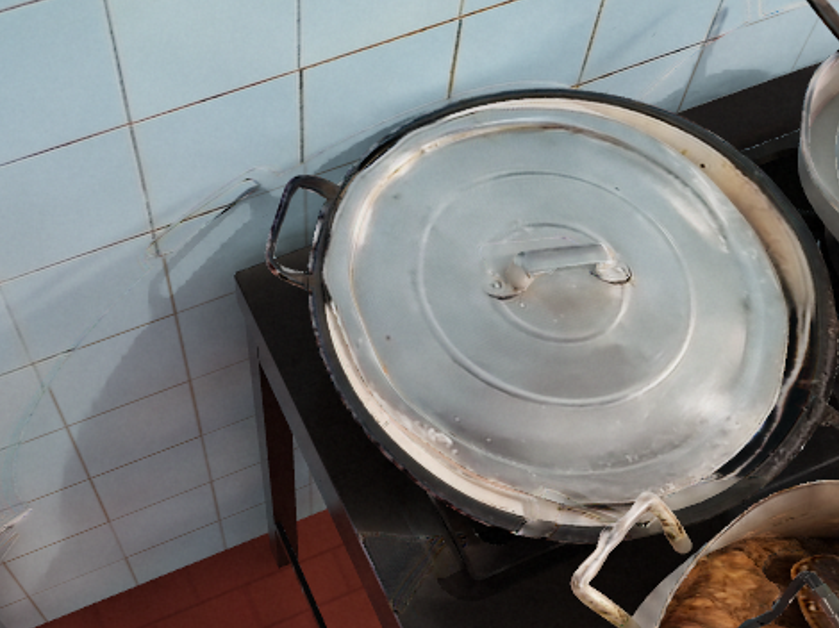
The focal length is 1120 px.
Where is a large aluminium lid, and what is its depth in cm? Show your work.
Pixel: (577, 305)
Edge pixels: (362, 171), (754, 432)
Span in the image = √((754 - 362)² + (432 - 171)²) = 471 px
Physical span ≈ 39.0 cm
Depth = focal length · physical span / span in the image = 1120 · 39.0 / 471 = 92.7 cm
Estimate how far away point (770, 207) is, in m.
0.986
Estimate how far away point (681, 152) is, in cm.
103.0
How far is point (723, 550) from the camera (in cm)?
88.2
